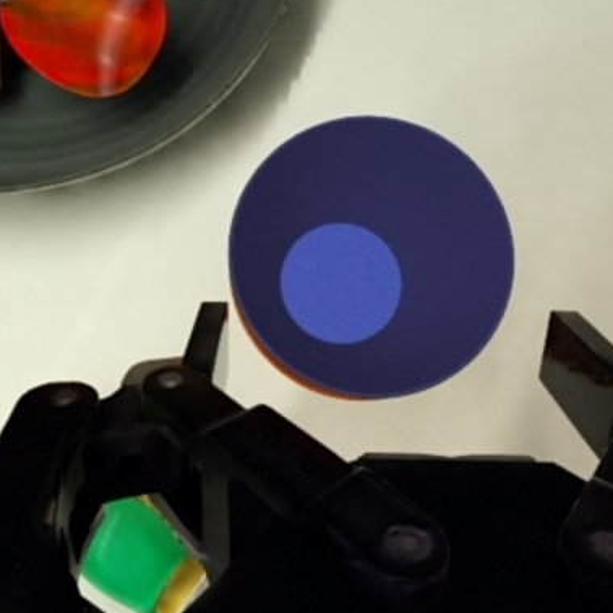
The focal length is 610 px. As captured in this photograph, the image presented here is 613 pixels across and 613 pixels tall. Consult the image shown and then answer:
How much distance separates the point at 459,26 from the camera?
272mm

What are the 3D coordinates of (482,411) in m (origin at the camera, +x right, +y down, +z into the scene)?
(0.073, 0.043, 0.259)

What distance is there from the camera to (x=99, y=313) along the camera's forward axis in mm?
254

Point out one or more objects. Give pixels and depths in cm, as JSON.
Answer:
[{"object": "blue cup", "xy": [381, 242], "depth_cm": 24.2}, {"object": "red safety glasses", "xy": [88, 39], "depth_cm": 22.5}]

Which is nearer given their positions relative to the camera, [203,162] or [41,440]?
[41,440]

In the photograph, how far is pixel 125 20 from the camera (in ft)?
0.731

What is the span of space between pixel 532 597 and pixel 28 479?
0.231 feet

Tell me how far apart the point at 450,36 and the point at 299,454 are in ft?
0.790

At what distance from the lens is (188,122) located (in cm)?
22.5

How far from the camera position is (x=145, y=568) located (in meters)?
0.205

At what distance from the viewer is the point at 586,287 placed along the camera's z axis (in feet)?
0.871

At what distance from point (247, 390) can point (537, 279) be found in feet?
0.438

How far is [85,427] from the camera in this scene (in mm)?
105

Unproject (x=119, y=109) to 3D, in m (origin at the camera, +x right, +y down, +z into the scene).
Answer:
(-0.081, -0.085, 0.252)

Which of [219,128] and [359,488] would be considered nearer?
[359,488]

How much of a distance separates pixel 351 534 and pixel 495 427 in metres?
0.196

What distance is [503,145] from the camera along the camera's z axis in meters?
0.268
